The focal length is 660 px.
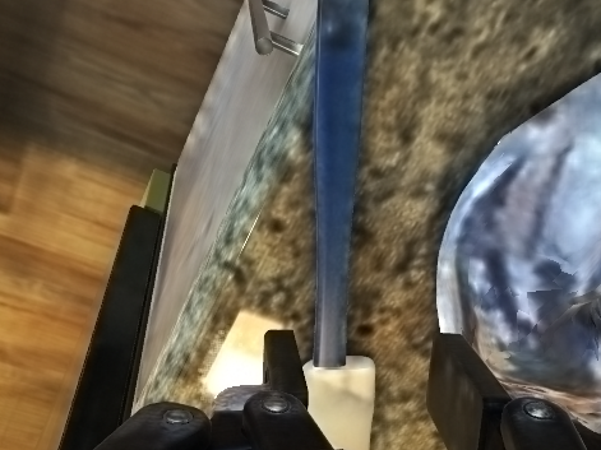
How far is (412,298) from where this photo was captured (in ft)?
0.940

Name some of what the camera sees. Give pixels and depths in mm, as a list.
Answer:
- silicone scraper (334,148): 243 mm

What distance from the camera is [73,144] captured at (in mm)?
1126

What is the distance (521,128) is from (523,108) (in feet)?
0.035

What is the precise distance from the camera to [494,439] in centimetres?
13.1

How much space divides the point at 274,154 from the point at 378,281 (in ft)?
0.234

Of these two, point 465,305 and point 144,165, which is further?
point 144,165

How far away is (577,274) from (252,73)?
45.2cm

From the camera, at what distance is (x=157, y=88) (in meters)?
1.096

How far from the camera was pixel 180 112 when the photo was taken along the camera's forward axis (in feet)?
3.674

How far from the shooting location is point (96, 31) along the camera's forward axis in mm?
1041

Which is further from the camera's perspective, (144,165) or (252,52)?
(144,165)

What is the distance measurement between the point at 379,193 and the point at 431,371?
104 millimetres

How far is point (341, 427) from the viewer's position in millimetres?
305

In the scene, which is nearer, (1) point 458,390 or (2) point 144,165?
(1) point 458,390

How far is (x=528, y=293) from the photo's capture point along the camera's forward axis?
220mm

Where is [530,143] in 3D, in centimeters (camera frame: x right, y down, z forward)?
(8.1, -2.9, 24.4)

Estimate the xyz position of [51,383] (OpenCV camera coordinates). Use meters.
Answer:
(-0.537, 0.341, 1.370)
